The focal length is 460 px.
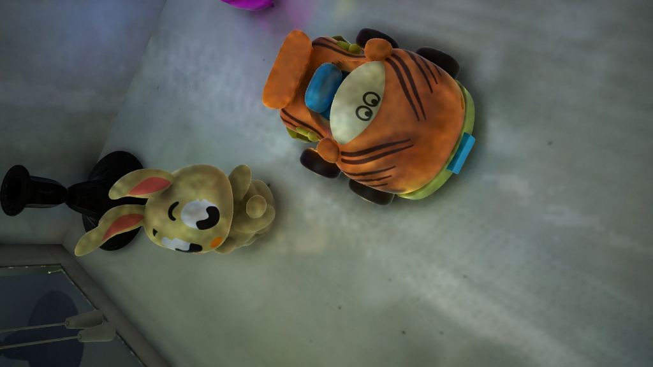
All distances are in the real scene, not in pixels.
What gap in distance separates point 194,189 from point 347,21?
167 mm

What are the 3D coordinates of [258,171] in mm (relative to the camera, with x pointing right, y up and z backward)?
(-53, 9, -358)

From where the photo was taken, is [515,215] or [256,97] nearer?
[515,215]

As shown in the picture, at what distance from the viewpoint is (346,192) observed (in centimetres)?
31.7

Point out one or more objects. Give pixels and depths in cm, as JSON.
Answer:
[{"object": "orange tiger toy car", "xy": [361, 116], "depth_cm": 24.5}, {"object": "yellow bunny toy", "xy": [207, 211], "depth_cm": 26.7}]

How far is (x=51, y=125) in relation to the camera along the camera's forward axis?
0.41 m

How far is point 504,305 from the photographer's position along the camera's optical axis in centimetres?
25.8

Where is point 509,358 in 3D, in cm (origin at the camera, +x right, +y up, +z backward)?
(10.1, -9.7, -25.3)

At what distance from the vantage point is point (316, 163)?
11.70 inches

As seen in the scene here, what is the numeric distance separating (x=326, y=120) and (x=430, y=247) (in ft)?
0.33

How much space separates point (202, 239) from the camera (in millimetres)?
275

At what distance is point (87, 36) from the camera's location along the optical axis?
0.40 m

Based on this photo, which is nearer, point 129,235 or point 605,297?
point 605,297

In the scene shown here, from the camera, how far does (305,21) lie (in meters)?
0.35

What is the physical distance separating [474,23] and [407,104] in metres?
0.09

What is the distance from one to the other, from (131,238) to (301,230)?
0.18 meters

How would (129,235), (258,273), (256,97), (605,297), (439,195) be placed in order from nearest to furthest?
(605,297) → (439,195) → (258,273) → (256,97) → (129,235)

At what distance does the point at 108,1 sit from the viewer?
1.314ft
